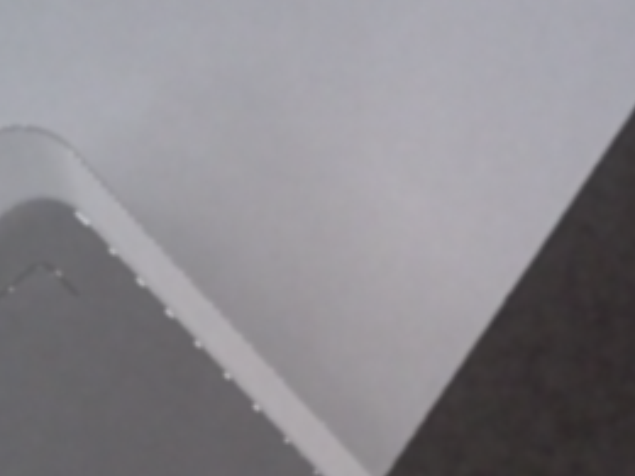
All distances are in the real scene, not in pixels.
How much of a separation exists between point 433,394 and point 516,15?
0.127m

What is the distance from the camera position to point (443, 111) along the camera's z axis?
3.166ft

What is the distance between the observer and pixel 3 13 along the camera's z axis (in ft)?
3.173

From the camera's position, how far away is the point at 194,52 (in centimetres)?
96.6

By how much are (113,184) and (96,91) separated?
31mm

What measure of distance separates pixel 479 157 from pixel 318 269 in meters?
0.064

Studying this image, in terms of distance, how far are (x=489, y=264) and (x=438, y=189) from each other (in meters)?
0.030

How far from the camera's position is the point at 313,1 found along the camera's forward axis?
97.1cm

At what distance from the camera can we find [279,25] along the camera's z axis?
3.178 feet

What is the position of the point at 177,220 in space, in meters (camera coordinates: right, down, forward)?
(-0.045, -0.005, 0.956)

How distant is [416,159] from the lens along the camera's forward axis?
0.962m

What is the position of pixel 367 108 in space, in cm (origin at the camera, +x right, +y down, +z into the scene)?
(1.6, -4.2, 96.5)

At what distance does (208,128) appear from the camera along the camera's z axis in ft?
3.156

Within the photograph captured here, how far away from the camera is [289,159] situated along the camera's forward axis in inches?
37.83

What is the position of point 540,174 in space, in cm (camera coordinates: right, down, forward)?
(7.2, -2.0, 96.2)

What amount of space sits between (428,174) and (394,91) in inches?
1.16

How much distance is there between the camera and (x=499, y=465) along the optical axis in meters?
1.635
